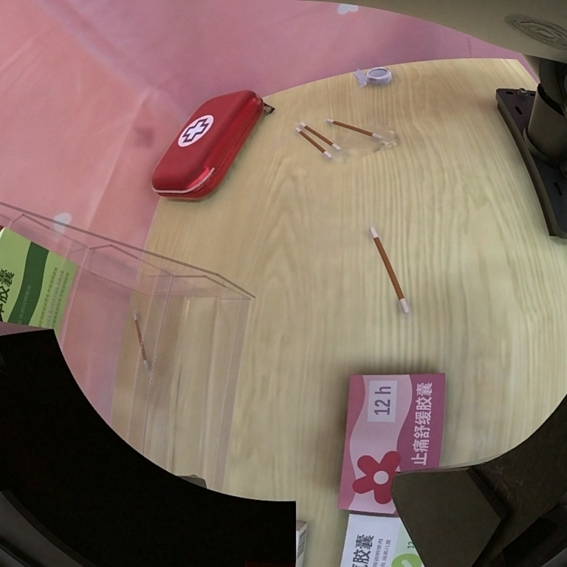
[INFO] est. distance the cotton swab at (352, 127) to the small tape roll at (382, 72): 12.9 cm
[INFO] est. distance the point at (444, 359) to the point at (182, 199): 37.8 cm
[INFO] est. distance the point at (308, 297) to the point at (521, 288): 18.6 cm
